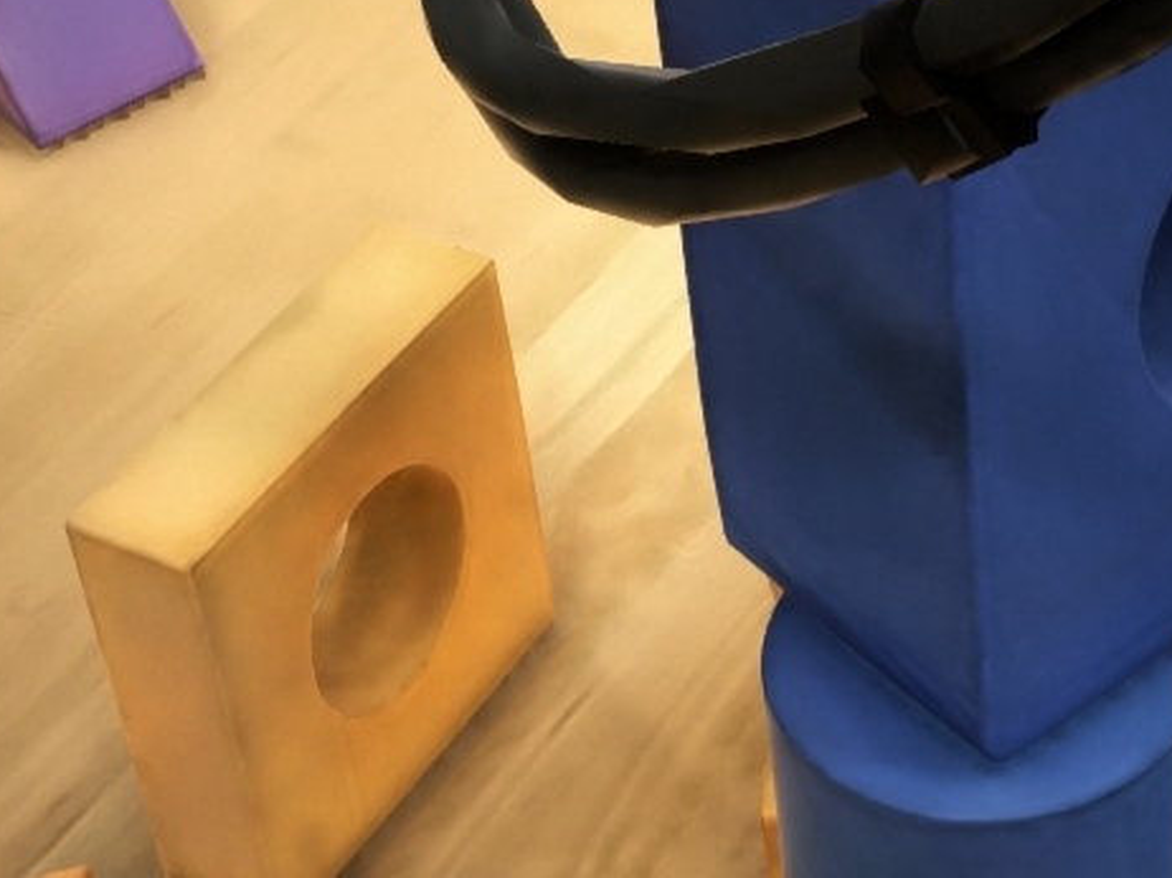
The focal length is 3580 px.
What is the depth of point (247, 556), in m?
0.498
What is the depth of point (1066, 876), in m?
0.298
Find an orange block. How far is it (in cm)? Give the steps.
Location: (285, 729)
Edge pixels: (134, 764), (517, 382)
Apparent span = sqrt((517 - 134)**2 + (764 - 382)**2) = 541 px
Real span ~ 8.1 cm
Depth = focal length * real span / apparent span = 3580 * 8.1 / 541 = 53.6 cm
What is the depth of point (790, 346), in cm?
28.7
